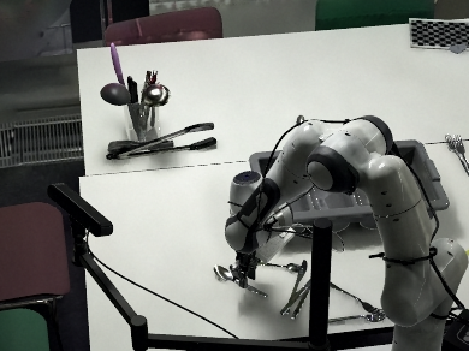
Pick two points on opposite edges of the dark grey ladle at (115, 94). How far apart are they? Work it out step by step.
Actual size ~ 8.7 cm
Edges: (100, 94), (129, 94)
Size in pixels = 129 - 100 = 29 px
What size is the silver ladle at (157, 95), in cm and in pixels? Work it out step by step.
Actual size ~ 8.4 cm
Edges: (141, 95), (170, 95)
Size in pixels = 170 - 141 = 29 px
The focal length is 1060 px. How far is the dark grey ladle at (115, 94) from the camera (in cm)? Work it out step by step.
Depth = focal length * actual size / size in pixels = 1060 * 8.7 / 29 = 318.0 cm
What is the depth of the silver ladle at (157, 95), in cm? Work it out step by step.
Depth = focal length * actual size / size in pixels = 1060 * 8.4 / 29 = 307.0 cm
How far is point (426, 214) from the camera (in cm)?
222.9
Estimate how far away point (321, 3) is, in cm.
407.3
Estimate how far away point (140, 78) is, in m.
3.65
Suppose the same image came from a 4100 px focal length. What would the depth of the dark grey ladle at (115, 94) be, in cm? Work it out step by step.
Depth = focal length * actual size / size in pixels = 4100 * 8.7 / 29 = 1230.0 cm
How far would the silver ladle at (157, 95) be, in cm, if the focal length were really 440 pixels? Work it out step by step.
Depth = focal length * actual size / size in pixels = 440 * 8.4 / 29 = 127.4 cm
